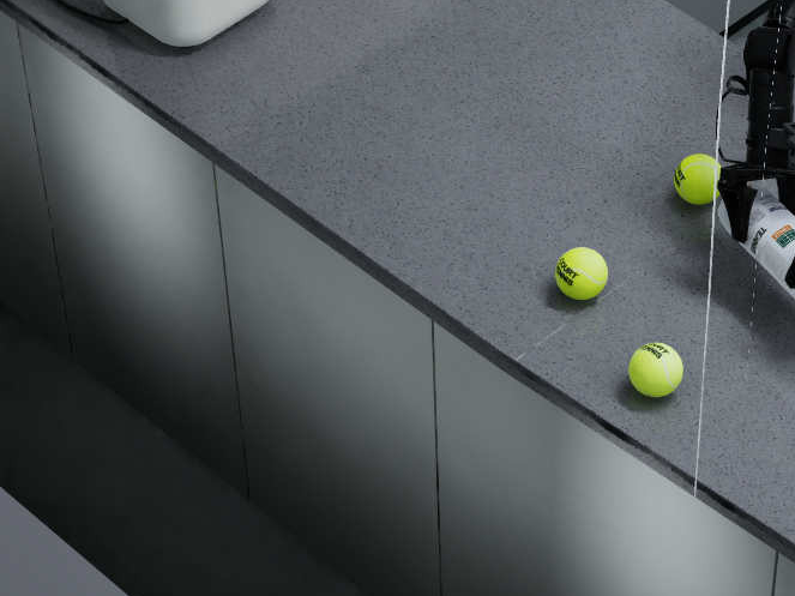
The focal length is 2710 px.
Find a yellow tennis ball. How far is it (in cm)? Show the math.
Position in the image: (648, 363)
Opposite edges: (628, 369), (683, 369)
Apparent size = 683 - 628 = 55 px
Physical size ≈ 6.8 cm
Distance from the camera = focal length * physical size / apparent size = 2710 * 6.8 / 55 = 335.1 cm
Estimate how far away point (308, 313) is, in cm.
382.9
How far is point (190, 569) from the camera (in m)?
4.23
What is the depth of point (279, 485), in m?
4.20
